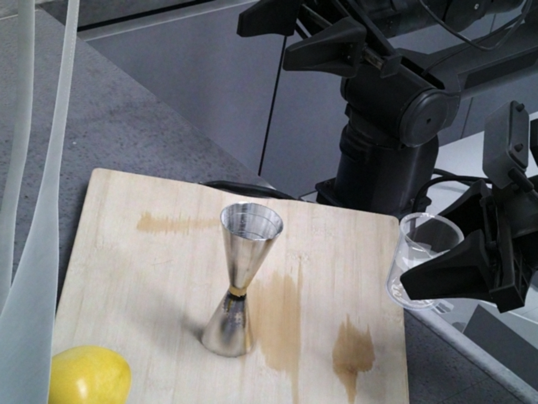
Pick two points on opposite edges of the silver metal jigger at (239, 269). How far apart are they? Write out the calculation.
Real size ≈ 12.1 cm
Edges: (218, 354), (256, 203)
Apparent size = √((256 - 218)² + (354 - 203)²) = 156 px
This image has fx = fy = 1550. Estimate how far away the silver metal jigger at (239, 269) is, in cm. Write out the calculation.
Distance = focal length · real size / apparent size = 1550 · 12.1 / 156 = 120.2 cm
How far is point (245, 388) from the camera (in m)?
1.150
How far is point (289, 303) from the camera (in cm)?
124.5
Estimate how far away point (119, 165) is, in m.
1.404
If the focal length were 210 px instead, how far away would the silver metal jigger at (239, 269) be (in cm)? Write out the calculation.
Distance = focal length · real size / apparent size = 210 · 12.1 / 156 = 16.3 cm
